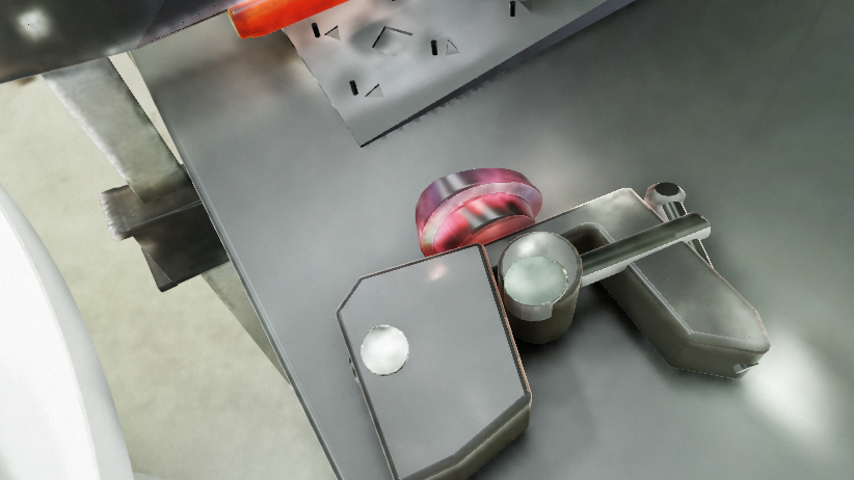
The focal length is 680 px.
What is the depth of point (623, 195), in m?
0.150
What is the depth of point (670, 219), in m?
0.147
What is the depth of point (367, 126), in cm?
18.7
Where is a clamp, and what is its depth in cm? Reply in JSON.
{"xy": [439, 334], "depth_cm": 13.7}
